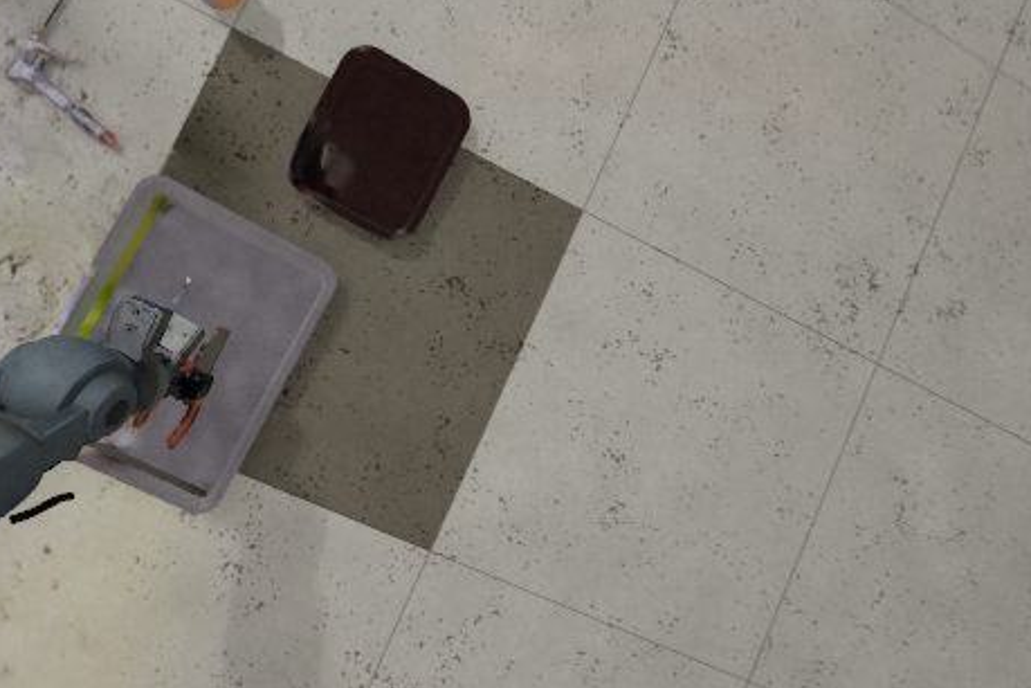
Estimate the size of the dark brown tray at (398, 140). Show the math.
Actual size ≈ 24.5 cm
Edge pixels: (340, 215), (418, 72)
Size in the image = sqrt((418 - 340)^2 + (215 - 72)^2) = 163 px
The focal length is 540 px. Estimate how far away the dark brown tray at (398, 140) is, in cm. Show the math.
Depth = focal length * actual size / size in the image = 540 * 24.5 / 163 = 81.2 cm
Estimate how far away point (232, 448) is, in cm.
80.9
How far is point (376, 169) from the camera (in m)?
0.821
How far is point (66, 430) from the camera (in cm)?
44.0
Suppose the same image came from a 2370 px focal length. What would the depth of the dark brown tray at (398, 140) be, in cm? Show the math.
Depth = focal length * actual size / size in the image = 2370 * 24.5 / 163 = 356.2 cm
